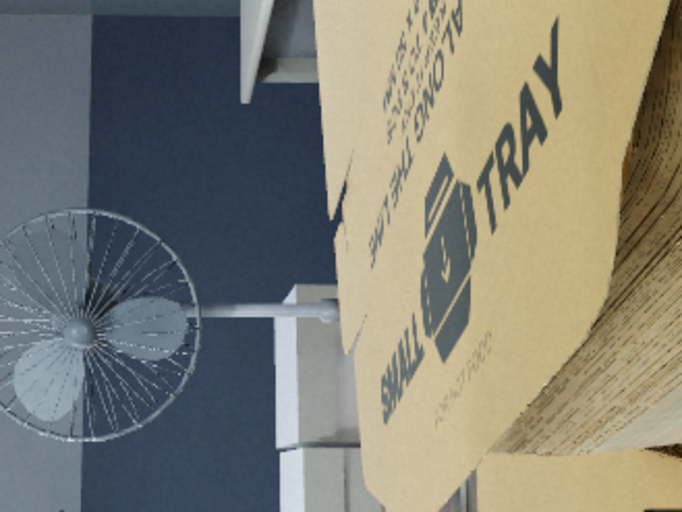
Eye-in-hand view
**What distance is the surface at (664,382) from the camera at in millimeters? Just the number.**
221

**how far away is the surface at (660,237) from the camera in this shot
I need it in millimeters. Just the number.**
171

**Next: the surface at (500,171) or the grey pedestal fan seen at (90,324), which is closer to the camera?**
surface at (500,171)

**Give me the depth of the surface at (658,494). I need it in millimeters. Just the number.**
410

